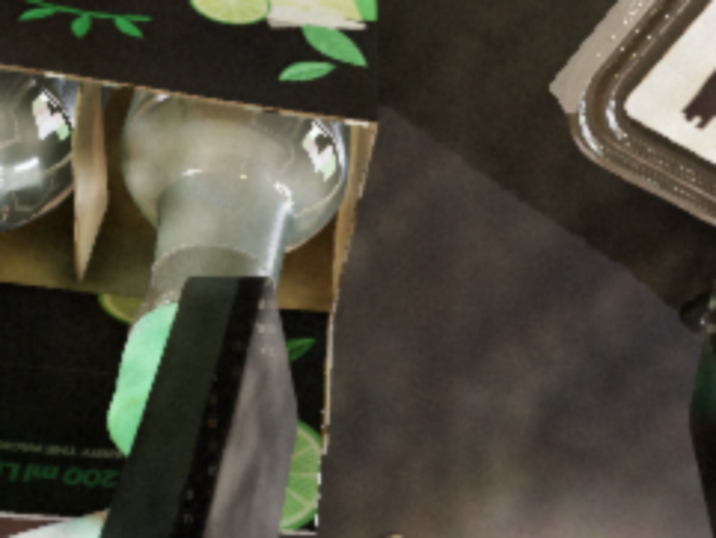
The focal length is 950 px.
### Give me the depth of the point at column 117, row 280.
220 millimeters

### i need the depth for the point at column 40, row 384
198 millimeters

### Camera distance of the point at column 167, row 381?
79 millimeters

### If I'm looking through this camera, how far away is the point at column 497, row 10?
288 millimeters

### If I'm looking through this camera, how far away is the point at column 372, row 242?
360 millimeters

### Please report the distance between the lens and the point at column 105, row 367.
203 millimeters

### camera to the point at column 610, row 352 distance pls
403 millimeters

